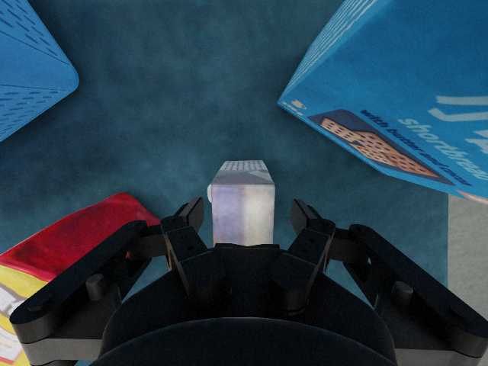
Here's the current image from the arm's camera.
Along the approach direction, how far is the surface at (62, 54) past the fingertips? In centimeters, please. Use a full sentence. Projected onto the approach axis, the distance from the fingertips to the surface at (62, 54) comes to 3.2 cm.
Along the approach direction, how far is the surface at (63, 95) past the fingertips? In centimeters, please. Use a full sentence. Projected onto the approach axis, the distance from the fingertips to the surface at (63, 95) comes to 3.4 cm.
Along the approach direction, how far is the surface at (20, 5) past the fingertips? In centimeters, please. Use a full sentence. Projected onto the approach axis, the distance from the fingertips to the surface at (20, 5) comes to 2.0 cm.
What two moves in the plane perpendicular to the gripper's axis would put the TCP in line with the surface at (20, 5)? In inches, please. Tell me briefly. It's 6.7 in to the left and 6.0 in up.
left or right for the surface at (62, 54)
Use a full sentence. The lateral correction needed for the surface at (62, 54) is to the left.
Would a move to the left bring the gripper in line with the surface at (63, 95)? yes
